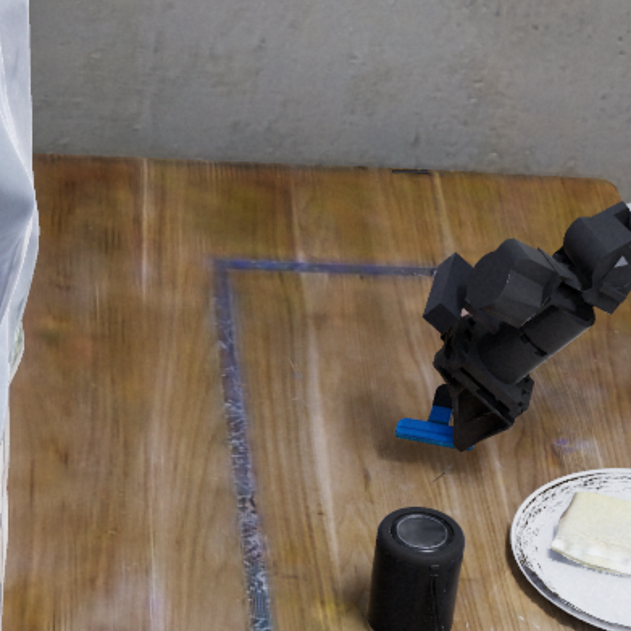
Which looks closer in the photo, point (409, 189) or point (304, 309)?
point (304, 309)

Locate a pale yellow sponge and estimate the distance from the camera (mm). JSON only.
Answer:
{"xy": [588, 531], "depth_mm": 2477}

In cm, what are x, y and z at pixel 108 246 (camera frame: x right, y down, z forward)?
(-23.0, -7.7, 288.0)

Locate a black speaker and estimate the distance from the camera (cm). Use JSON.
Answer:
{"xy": [404, 534], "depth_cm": 232.4}

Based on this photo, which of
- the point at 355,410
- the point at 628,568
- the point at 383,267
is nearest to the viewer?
the point at 628,568

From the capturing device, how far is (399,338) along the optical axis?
2.779 m

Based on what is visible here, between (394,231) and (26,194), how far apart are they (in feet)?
4.951

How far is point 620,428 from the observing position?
2.677 meters

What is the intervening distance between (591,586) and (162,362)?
53.4 cm

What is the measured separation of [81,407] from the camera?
8.596ft

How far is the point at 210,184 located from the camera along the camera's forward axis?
3.012 m

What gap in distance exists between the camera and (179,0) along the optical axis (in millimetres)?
2953

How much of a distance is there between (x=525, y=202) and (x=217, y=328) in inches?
18.66

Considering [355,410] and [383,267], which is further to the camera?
[383,267]

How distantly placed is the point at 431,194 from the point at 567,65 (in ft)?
0.716

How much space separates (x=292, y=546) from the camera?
8.083 feet

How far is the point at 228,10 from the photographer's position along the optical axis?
2.963 meters

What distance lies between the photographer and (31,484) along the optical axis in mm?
2506

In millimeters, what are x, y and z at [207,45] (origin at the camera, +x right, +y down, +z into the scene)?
(-125, -311, 2985)
